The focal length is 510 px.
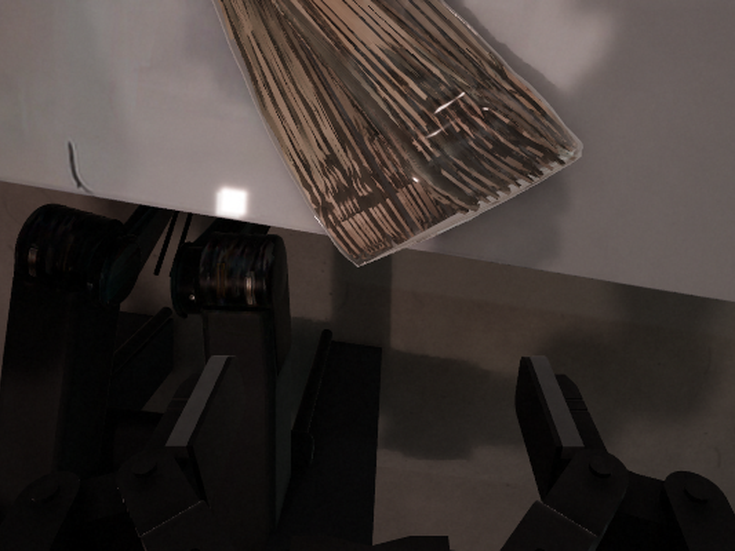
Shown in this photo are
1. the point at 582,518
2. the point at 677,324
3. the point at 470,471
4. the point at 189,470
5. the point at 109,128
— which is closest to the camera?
the point at 582,518

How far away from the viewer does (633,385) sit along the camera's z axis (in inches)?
48.86

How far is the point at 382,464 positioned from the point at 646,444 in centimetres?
69.5

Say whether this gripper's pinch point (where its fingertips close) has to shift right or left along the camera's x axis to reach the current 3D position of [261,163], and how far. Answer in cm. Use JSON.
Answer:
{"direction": "left", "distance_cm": 7.5}

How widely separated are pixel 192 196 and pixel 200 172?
0.018 m

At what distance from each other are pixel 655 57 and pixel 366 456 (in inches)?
28.96

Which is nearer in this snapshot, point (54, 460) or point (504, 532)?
point (54, 460)

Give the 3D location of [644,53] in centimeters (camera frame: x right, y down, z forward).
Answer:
(17.3, -13.9, 30.9)

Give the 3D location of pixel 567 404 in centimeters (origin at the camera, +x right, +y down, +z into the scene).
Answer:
(5.4, 3.5, 13.5)

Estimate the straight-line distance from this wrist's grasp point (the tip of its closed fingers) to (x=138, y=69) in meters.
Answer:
0.274

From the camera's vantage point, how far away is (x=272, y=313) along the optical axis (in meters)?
0.628

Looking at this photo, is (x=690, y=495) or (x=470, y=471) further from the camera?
(x=470, y=471)

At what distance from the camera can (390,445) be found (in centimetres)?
133.7

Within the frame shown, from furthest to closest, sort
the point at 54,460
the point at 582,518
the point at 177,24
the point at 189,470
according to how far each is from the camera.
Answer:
the point at 54,460, the point at 177,24, the point at 189,470, the point at 582,518

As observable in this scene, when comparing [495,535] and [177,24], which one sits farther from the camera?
[495,535]

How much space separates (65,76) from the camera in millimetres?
334

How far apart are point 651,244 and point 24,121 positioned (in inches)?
16.97

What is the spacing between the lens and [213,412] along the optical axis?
0.445 feet

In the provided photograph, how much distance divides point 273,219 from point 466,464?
1176mm

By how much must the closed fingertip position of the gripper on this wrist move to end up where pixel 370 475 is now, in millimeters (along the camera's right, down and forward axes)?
(1, 295, 662)

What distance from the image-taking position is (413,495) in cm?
139.0

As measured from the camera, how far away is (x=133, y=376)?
1062mm

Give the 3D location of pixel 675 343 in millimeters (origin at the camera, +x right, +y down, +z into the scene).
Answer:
(746, 166, 1197)

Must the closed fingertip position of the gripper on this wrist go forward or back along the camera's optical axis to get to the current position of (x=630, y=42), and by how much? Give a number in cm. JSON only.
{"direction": "forward", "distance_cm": 14.5}

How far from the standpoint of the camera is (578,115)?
1.062 ft

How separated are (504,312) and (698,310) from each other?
460 mm

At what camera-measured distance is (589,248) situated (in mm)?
354
